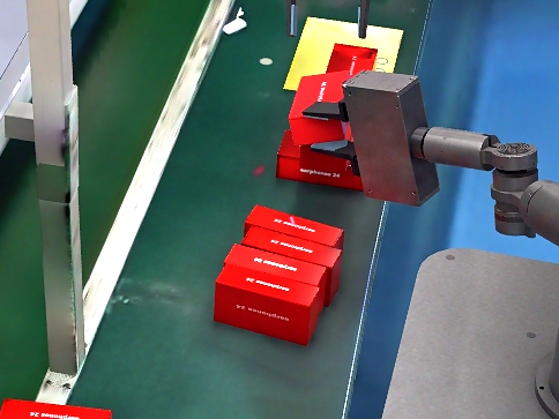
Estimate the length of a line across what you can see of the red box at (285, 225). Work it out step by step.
Real span ≈ 12.7 cm
Edges: (244, 220), (343, 233)
Span in pixels = √((343 - 244)² + (233 - 220)²) = 100 px
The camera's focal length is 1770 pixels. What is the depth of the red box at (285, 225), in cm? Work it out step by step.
Distance = focal length × real span / span in pixels = 1770 × 12.7 / 100 = 224.8 cm
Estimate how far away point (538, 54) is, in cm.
387.9
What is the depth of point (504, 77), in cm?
379.9
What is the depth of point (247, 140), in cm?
251.6
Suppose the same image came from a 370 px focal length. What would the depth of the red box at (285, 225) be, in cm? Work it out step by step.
Distance = focal length × real span / span in pixels = 370 × 12.7 / 100 = 47.0 cm
